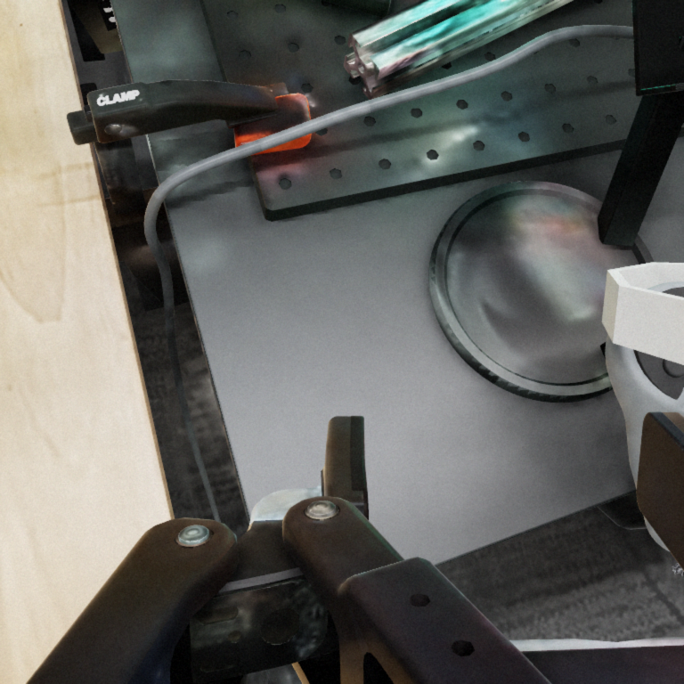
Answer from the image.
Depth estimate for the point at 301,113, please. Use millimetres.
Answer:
about 369 millimetres
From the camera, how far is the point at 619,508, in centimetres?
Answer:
about 106.5 centimetres
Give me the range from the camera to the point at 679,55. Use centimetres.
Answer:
about 32.4 centimetres
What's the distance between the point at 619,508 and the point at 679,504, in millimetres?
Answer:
about 998 millimetres
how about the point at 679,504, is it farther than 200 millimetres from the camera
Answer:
no
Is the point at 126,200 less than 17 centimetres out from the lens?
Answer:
no
